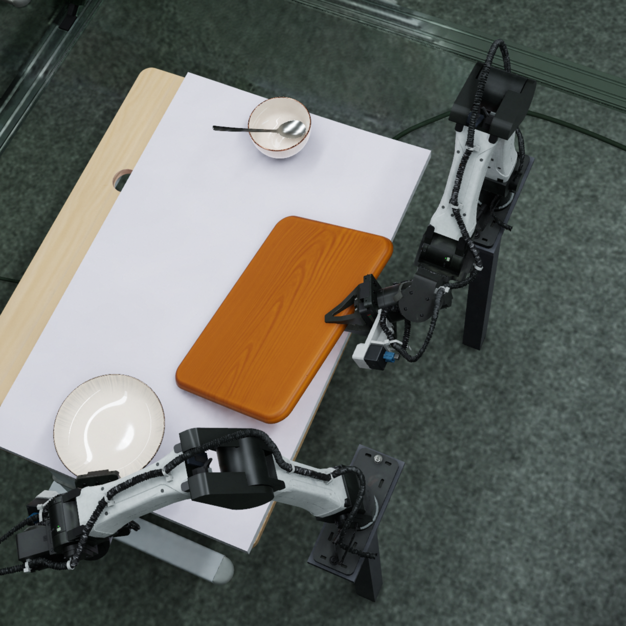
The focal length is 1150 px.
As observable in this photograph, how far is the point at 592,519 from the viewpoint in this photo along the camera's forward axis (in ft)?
8.06

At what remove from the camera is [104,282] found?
2048 millimetres

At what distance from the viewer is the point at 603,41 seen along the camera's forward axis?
296.2cm

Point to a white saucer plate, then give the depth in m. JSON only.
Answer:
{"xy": [96, 431], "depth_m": 1.841}

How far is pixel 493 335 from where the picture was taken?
264.9 cm

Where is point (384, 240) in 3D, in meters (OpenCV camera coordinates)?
(0.118, -0.120, 1.906)

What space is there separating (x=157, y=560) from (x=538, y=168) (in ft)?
4.27

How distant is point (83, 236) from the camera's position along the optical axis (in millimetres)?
2112

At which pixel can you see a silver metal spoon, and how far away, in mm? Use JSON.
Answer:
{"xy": [298, 130], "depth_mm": 2119}

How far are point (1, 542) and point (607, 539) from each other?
1315 mm

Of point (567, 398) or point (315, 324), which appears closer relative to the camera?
point (315, 324)

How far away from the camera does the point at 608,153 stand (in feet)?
9.27

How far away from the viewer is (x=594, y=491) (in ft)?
8.14

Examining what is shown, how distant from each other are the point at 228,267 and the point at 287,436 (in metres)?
0.34

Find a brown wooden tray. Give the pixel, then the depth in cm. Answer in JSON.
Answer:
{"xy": [296, 276], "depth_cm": 195.1}

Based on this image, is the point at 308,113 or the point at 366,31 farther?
the point at 366,31

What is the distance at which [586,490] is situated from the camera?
2484 millimetres

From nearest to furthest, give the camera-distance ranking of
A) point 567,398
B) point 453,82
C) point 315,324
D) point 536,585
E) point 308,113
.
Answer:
1. point 315,324
2. point 308,113
3. point 536,585
4. point 567,398
5. point 453,82

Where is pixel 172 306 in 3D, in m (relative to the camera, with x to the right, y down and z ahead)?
(-0.246, -0.012, 2.018)

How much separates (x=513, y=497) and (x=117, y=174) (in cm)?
108.9
